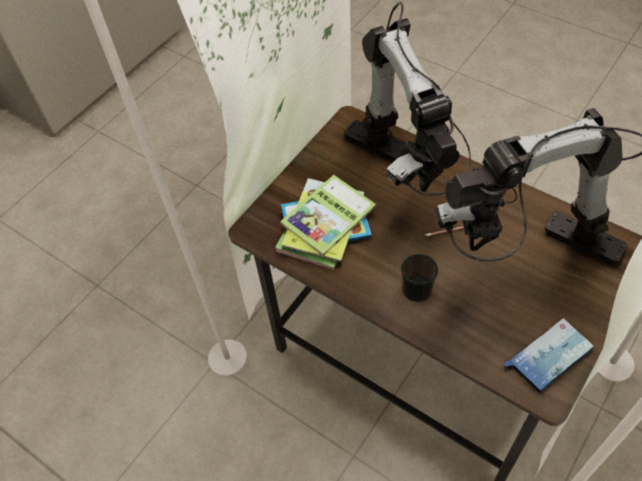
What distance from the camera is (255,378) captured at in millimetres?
2459

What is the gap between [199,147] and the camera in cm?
311.1

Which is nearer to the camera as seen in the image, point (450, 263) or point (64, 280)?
point (450, 263)

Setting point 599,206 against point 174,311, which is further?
point 174,311

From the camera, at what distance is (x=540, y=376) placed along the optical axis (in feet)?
5.277

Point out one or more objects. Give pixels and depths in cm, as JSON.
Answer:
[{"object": "black mesh pen cup", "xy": [417, 265], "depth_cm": 176.3}, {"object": "yellow book", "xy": [297, 243], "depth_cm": 182.7}, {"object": "blue landscape box", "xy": [563, 347], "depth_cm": 164.6}, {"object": "green cartoon book", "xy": [320, 217], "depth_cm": 185.7}, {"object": "blue book", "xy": [357, 230], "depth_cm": 186.3}]

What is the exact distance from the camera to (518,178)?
4.509 feet

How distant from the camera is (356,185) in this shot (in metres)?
1.983

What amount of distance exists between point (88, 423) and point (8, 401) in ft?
1.036

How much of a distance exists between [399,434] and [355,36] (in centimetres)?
204.2

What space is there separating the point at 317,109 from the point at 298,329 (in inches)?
34.92

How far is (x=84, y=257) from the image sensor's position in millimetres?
2800

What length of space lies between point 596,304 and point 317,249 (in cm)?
71.1

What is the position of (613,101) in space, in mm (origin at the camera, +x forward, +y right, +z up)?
(3132, 1317, 627)

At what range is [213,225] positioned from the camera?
2.855m

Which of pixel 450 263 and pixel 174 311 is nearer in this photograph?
pixel 450 263

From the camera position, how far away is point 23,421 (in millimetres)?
2416

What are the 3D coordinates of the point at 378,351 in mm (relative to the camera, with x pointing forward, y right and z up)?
(2494, 205, -397)
